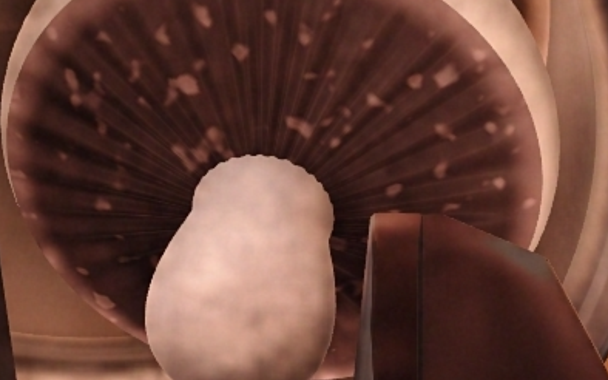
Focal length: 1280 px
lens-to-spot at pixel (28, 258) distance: 135 mm
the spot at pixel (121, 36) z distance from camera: 94 mm
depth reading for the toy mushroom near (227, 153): 97 mm
